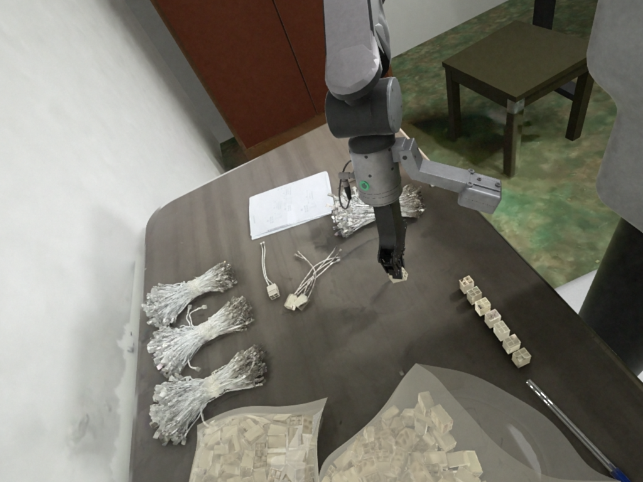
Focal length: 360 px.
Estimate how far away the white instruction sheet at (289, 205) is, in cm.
86.5
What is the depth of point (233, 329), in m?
0.687
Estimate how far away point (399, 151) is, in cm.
42.3
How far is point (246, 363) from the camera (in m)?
0.609
